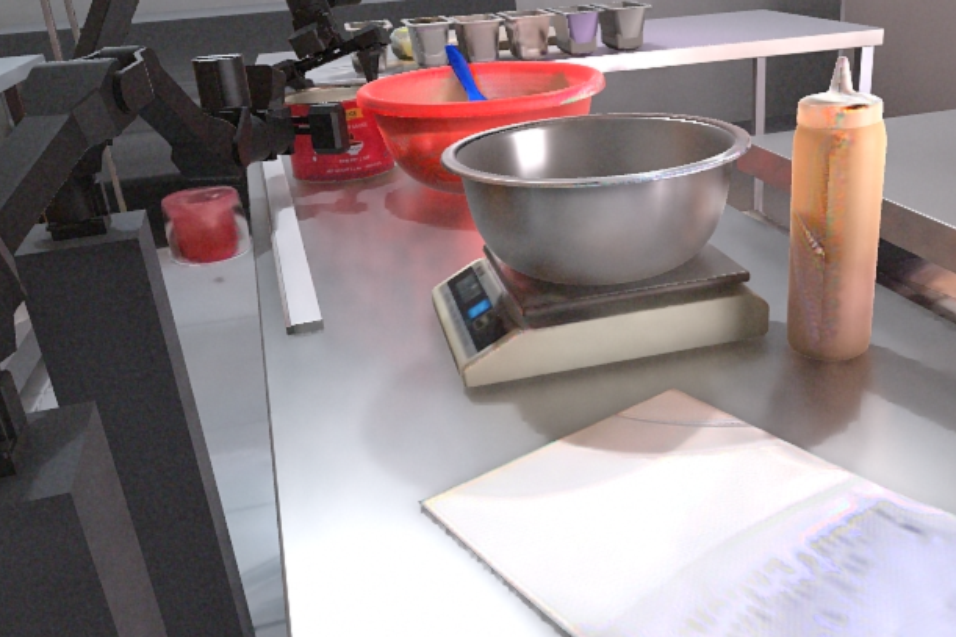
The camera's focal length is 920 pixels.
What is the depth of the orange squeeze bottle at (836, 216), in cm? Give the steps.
Actual size ≈ 17.3 cm
Edges: (832, 359), (840, 130)
Size in the image = √((840 - 832)² + (359 - 130)²) = 229 px
Depth = focal length × actual size / size in the image = 920 × 17.3 / 229 = 69.5 cm
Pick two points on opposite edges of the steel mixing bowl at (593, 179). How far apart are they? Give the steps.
Actual size ≈ 19.6 cm
Edges: (466, 198), (727, 198)
Size in the image = 727 - 466 = 261 px
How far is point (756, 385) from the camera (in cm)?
68.0
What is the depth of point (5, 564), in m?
0.608
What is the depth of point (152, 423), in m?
1.214
